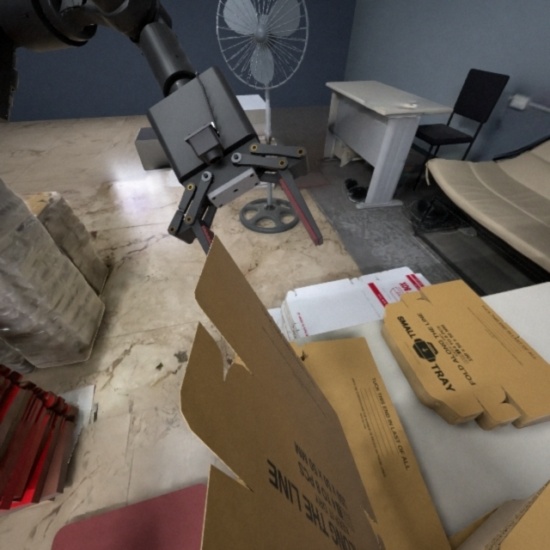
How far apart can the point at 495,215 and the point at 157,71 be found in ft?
5.62

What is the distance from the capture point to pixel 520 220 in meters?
1.38

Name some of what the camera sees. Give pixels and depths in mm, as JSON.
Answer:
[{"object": "cardboard blank", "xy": [303, 461], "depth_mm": 131}, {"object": "grey pedestal fan", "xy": [290, 17], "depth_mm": 1212}]

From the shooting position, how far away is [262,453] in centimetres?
9.7

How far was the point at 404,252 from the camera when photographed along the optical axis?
71.66 inches

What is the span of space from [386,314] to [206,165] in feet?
1.32

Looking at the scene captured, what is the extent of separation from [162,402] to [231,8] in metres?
1.82

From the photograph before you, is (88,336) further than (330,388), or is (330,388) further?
(88,336)

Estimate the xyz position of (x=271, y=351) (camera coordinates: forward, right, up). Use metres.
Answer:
(0.179, -0.003, -0.053)

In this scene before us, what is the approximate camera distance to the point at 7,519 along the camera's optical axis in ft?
2.79

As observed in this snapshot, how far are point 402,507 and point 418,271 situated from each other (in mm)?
1623

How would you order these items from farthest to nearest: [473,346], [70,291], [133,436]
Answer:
[70,291], [133,436], [473,346]

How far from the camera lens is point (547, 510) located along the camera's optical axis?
0.21 metres

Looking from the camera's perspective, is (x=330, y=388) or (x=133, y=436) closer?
(x=330, y=388)

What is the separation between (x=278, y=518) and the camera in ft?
0.28

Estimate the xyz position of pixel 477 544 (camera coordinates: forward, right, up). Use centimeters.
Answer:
(25.3, 19.8, -26.3)

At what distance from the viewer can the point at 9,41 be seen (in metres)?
0.40

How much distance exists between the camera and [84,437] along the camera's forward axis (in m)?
1.01
